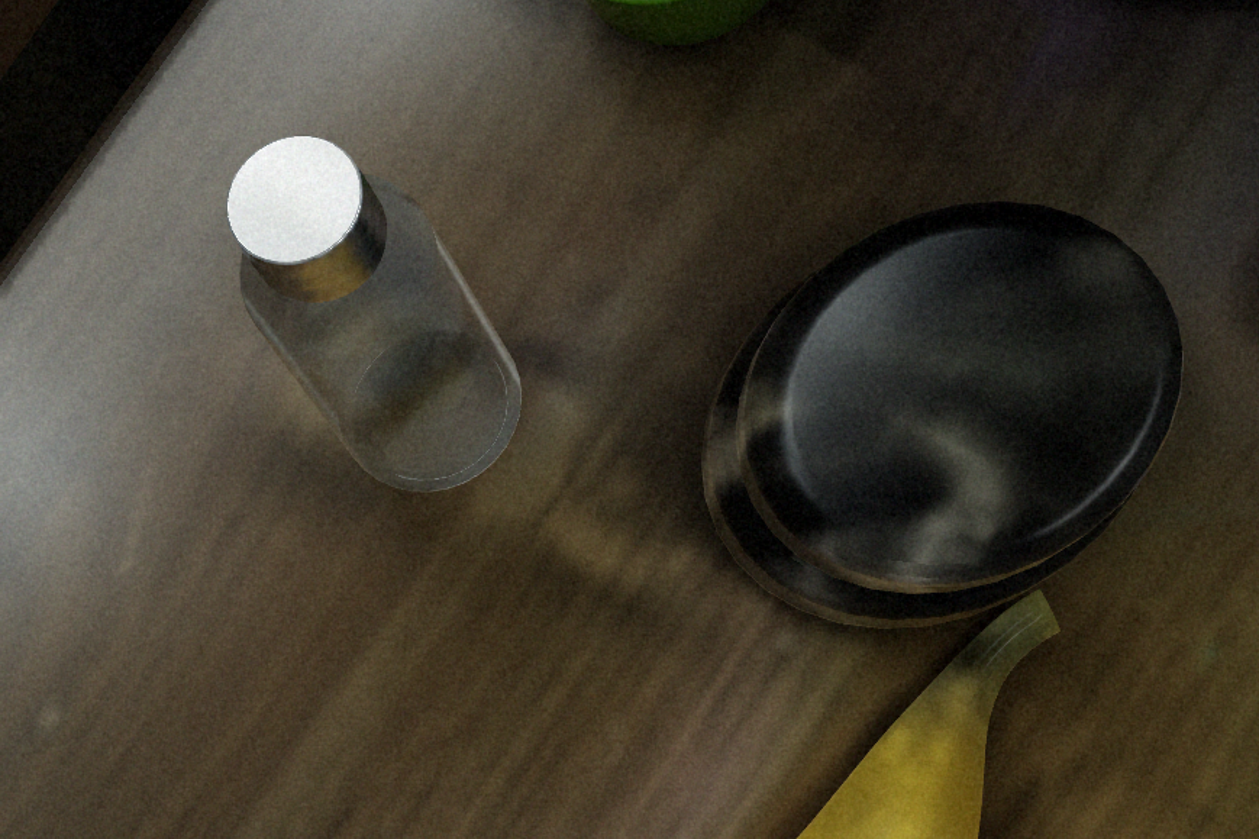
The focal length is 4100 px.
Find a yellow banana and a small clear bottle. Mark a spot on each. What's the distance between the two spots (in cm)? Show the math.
Yellow banana: at (898, 780), depth: about 67.8 cm
Small clear bottle: at (355, 351), depth: about 67.6 cm
Offset across the image: about 11.4 cm
Depth offset = 67.8 - 67.6 = 0.2 cm
Straight-line distance = sqrt(offset across the image^2 + depth offset^2) = sqrt(11.4^2 + 0.2^2) = 11.4 cm
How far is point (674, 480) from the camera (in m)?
0.732
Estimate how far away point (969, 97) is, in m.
0.750
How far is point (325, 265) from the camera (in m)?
0.658
